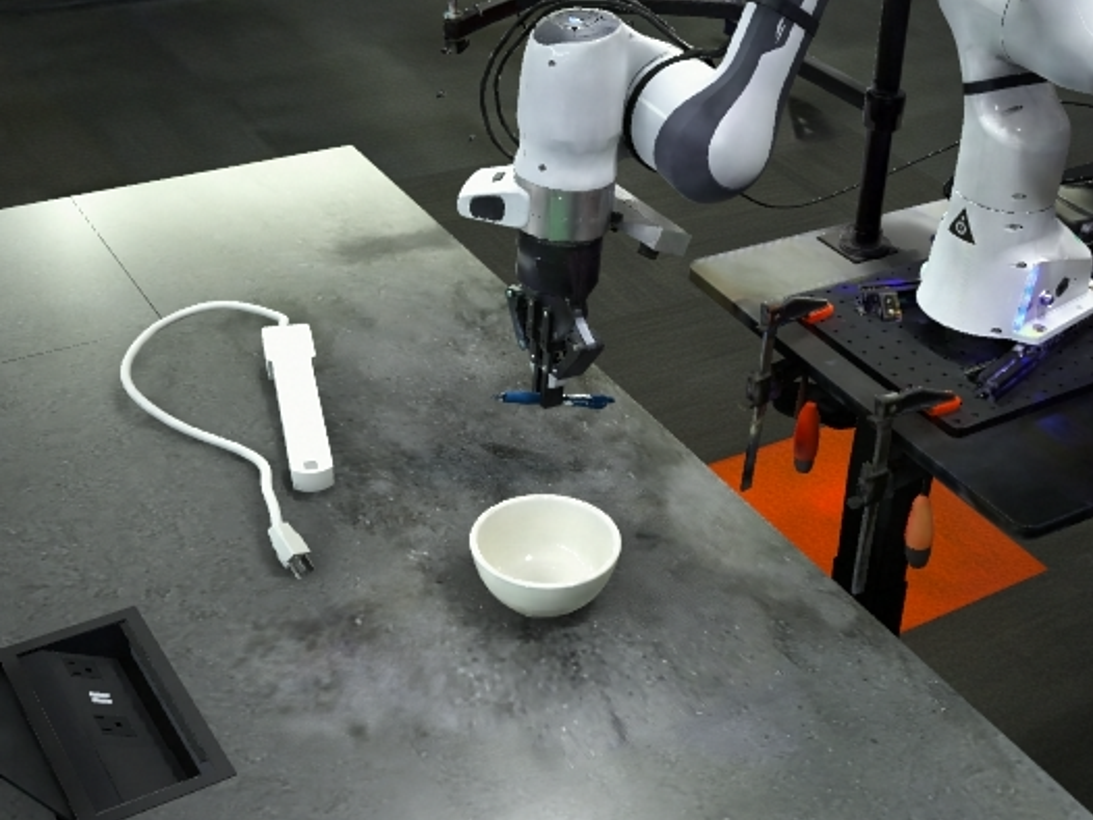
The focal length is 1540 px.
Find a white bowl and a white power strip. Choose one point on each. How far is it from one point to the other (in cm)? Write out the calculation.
White bowl: pixel (516, 563), depth: about 139.7 cm
White power strip: pixel (298, 416), depth: about 152.6 cm
Gap in the image plane: about 26.8 cm
Depth gap = 152.6 - 139.7 = 12.9 cm
Straight-line distance = sqrt(gap in the image plane^2 + depth gap^2) = sqrt(26.8^2 + 12.9^2) = 29.7 cm
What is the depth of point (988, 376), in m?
1.632
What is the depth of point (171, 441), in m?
1.526
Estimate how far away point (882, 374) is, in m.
1.667
